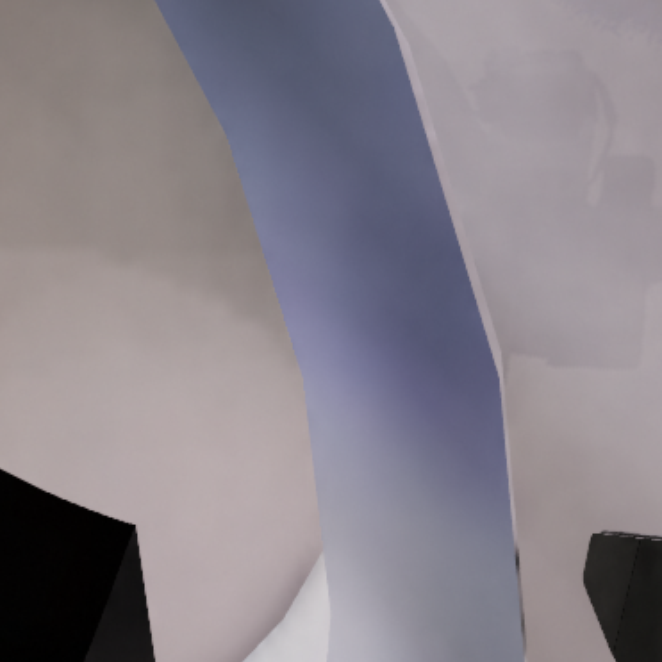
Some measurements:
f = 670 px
Query: Do we move right or left to line up with the spot at pixel (286, 343)?
Options: left | right
Result: left
Query: how much further does the gripper need to advance to be level with the spot at pixel (286, 343)
Options: 8.1 cm | 4.8 cm
Result: 8.1 cm
